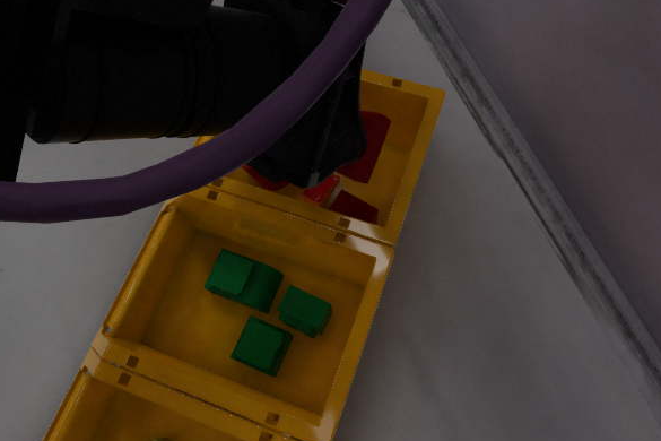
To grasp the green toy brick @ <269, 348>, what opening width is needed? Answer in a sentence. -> The green toy brick @ <269, 348> measures 3.4 cm across.
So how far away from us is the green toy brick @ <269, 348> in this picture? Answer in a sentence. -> The picture puts the green toy brick @ <269, 348> at a depth of 33.1 cm.
